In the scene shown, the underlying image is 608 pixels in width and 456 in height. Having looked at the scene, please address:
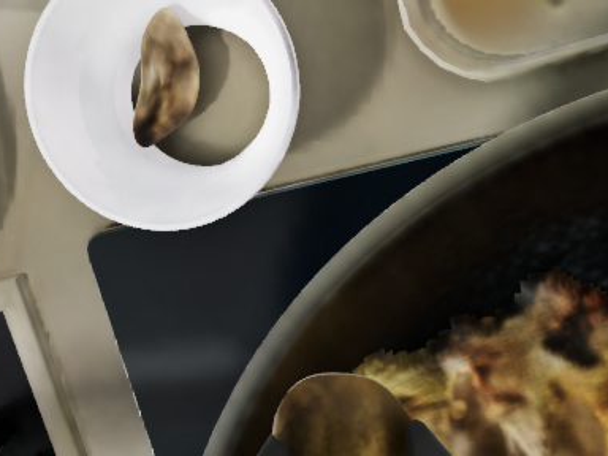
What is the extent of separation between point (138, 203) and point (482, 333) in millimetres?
153

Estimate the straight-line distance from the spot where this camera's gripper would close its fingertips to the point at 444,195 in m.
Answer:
0.066

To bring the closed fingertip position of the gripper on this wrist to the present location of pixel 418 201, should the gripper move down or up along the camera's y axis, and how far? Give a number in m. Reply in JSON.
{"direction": "up", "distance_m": 0.045}

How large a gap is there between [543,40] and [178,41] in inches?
6.44

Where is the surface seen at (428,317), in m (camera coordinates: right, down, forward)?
(0.044, 0.032, 0.221)

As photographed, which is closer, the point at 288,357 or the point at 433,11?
the point at 288,357

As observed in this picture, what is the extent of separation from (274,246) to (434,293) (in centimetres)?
10.8

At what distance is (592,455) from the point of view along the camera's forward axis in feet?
0.764

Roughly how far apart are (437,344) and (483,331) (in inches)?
0.70

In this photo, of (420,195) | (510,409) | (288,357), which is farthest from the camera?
(510,409)

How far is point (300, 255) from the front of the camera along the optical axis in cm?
30.3

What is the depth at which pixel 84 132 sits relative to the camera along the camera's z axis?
28.1 centimetres

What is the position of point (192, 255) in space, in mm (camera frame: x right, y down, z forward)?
(-54, 13, 306)

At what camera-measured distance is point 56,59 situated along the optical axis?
26.7cm

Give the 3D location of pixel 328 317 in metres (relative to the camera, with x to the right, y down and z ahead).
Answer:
(0.007, 0.026, 0.179)

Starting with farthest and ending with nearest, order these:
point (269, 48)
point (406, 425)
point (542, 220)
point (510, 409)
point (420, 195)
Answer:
point (269, 48), point (510, 409), point (542, 220), point (420, 195), point (406, 425)

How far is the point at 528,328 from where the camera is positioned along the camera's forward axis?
226 millimetres

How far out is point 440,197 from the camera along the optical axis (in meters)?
0.147

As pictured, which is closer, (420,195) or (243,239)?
(420,195)

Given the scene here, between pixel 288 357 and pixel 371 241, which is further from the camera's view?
pixel 288 357

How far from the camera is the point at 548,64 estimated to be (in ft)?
0.874

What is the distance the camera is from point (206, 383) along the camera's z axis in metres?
0.320

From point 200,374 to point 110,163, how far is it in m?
0.114

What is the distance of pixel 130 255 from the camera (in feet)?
1.010

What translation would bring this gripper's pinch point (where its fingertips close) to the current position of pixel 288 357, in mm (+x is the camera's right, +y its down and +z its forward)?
(-12, -3, 66)

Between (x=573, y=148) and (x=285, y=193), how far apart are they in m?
0.155

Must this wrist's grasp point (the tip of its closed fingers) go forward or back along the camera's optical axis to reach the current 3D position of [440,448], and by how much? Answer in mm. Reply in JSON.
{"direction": "back", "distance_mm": 17}
